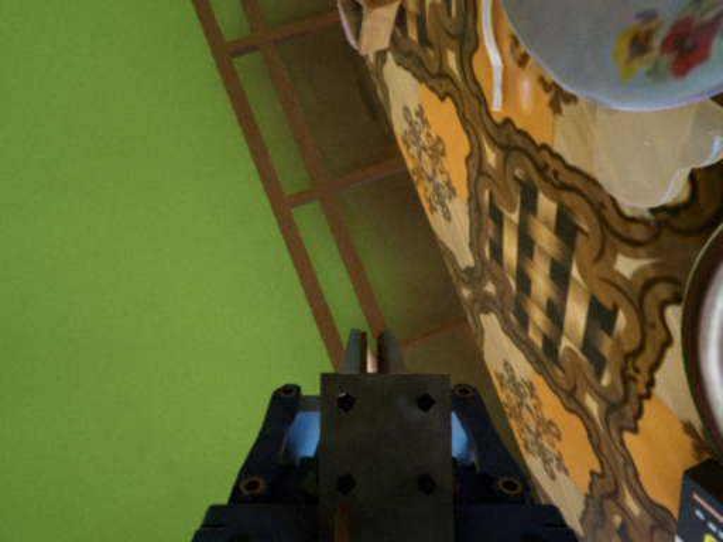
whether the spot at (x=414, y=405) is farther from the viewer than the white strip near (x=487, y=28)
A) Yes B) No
B) No
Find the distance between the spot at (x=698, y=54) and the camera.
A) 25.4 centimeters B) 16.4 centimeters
B) 16.4 centimeters
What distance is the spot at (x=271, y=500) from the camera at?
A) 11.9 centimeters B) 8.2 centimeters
A) 11.9 centimeters
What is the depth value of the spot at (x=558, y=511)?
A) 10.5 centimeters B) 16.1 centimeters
A) 10.5 centimeters
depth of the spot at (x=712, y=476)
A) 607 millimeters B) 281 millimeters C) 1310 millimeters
B) 281 millimeters
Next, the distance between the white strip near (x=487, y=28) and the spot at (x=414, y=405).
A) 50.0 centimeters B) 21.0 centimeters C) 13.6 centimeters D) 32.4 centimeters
D) 32.4 centimeters
